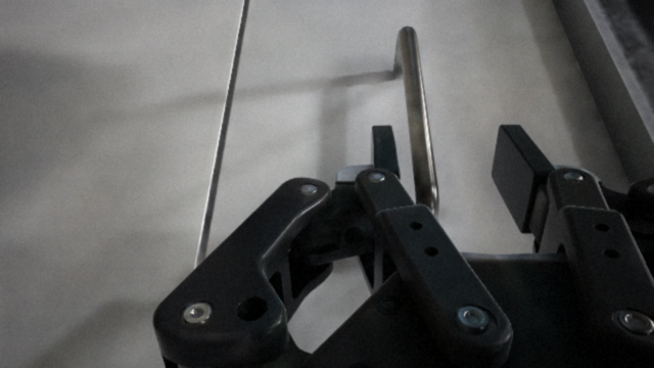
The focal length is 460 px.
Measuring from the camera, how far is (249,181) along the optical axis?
0.198m

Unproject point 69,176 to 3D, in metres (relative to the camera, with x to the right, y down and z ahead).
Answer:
(-0.113, -0.003, 0.203)

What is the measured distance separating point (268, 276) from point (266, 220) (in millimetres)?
15

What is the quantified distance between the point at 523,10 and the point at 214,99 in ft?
0.574

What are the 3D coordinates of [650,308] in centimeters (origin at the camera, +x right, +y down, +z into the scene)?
(5.3, 2.0, 7.6)

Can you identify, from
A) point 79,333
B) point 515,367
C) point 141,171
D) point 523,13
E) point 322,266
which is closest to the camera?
point 515,367

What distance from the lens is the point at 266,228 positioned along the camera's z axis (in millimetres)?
108

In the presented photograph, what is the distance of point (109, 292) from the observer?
0.172 metres

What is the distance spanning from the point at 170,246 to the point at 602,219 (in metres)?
0.147

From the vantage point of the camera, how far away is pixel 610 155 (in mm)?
199

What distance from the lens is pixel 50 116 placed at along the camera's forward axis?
22.4 centimetres

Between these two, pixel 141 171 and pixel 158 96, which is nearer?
pixel 141 171

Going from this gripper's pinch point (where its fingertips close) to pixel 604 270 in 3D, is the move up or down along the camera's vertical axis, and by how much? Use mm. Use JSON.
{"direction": "down", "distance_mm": 29}

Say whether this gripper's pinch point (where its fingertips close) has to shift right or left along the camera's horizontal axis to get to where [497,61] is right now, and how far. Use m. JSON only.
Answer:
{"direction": "right", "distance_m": 0.043}

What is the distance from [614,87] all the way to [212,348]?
20.6cm

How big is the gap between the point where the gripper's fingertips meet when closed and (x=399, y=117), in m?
0.049

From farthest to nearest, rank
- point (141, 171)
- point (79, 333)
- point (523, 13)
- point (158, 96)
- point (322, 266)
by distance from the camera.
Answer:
point (523, 13) > point (158, 96) > point (141, 171) > point (79, 333) > point (322, 266)

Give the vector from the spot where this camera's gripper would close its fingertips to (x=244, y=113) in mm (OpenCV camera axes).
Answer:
(-82, -21, 49)

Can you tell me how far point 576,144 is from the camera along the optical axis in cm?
20.3

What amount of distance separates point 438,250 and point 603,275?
0.029 meters

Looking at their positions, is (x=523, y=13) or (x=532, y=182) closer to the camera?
(x=532, y=182)

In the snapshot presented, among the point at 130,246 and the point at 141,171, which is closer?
the point at 130,246

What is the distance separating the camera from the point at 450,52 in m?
0.239

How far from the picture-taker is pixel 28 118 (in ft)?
0.735

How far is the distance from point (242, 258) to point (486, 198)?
12.3 centimetres

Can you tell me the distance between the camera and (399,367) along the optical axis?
7.7cm

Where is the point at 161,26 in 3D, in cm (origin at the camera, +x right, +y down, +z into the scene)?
(-9.2, -8.8, 26.0)
